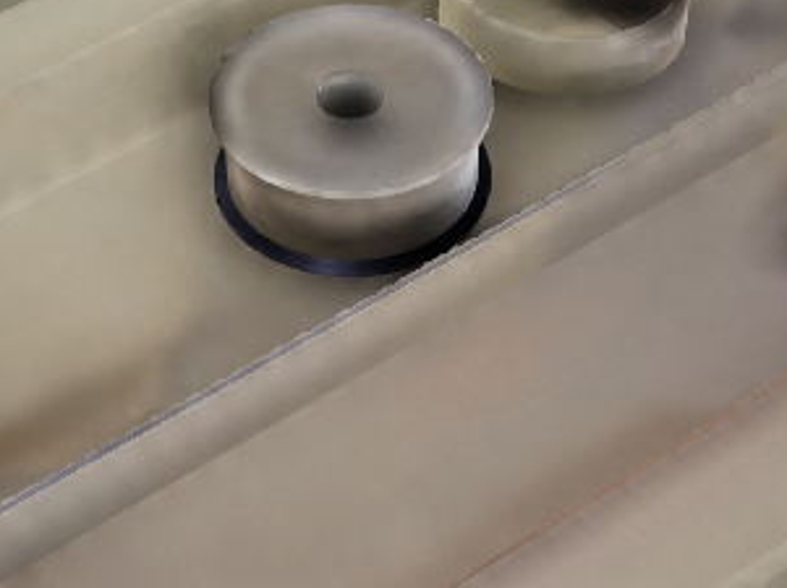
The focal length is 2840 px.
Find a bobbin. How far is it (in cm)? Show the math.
Location: (328, 176)
Edges: (220, 141), (481, 141)
Span in pixels = 481 - 220 = 261 px
True span ≈ 2.3 cm
Distance from the camera = focal length · true span / span in pixels = 2840 · 2.3 / 261 = 25.0 cm
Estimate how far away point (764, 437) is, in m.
0.221
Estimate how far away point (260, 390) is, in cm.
23.7
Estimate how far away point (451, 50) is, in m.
0.260
